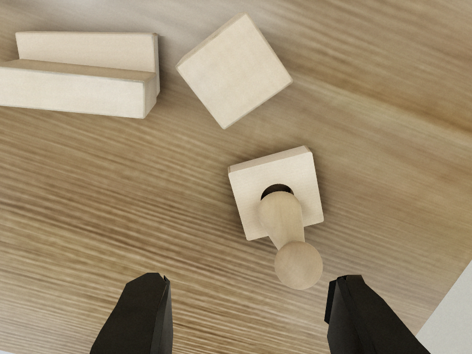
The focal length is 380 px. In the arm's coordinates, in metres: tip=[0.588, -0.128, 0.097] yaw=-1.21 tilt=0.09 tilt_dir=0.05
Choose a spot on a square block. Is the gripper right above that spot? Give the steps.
Square block: pixel (284, 170)
Spot straight below the gripper: (235, 193)
Gap right in the picture ≈ 0.026 m
Gap up in the picture ≈ 0.013 m
Picture right, in the arm's axes = (cos(yaw), sin(yaw)) = (cos(-1.21), sin(-1.21)) = (0.353, -0.936)
Picture up, in the arm's axes = (-sin(yaw), cos(yaw)) = (0.936, 0.353)
Move = gap right × picture right + gap up × picture up = 0.026 × (0.353, -0.936) + 0.013 × (0.936, 0.353) = (0.021, -0.020) m
Target = tip + move = (0.588, -0.128) + (0.021, -0.020) = (0.609, -0.148) m
Distance to move = √(0.021² + (-0.020)²) = 0.029 m
Lined up (within 0.02 m)? 0.029 ≥ 0.02, so no
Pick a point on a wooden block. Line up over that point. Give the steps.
Wooden block: pixel (134, 91)
Spot straight below the gripper: (235, 193)
Gap right in the picture ≈ -0.043 m
Gap up in the picture ≈ 0.060 m
Picture right, in the arm's axes = (cos(yaw), sin(yaw)) = (cos(-1.21), sin(-1.21)) = (0.353, -0.936)
Picture up, in the arm's axes = (-sin(yaw), cos(yaw)) = (0.936, 0.353)
Move = gap right × picture right + gap up × picture up = -0.043 × (0.353, -0.936) + 0.060 × (0.936, 0.353) = (0.041, 0.061) m
Target = tip + move = (0.588, -0.128) + (0.041, 0.061) = (0.629, -0.067) m
Distance to move = √(0.041² + 0.061²) = 0.073 m
Lined up already (within 0.02 m)? 0.073 ≥ 0.02, so no
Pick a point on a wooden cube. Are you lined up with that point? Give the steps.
Wooden cube: pixel (243, 52)
Spot straight below the gripper: (235, 193)
Gap right in the picture ≈ -0.001 m
Gap up in the picture ≈ 0.076 m
Picture right, in the arm's axes = (cos(yaw), sin(yaw)) = (cos(-1.21), sin(-1.21)) = (0.353, -0.936)
Picture up, in the arm's axes = (-sin(yaw), cos(yaw)) = (0.936, 0.353)
Move = gap right × picture right + gap up × picture up = -0.001 × (0.353, -0.936) + 0.076 × (0.936, 0.353) = (0.071, 0.028) m
Target = tip + move = (0.588, -0.128) + (0.071, 0.028) = (0.659, -0.100) m
Distance to move = √(0.071² + 0.028²) = 0.076 m
Lined up (within 0.02 m)? 0.076 ≥ 0.02, so no
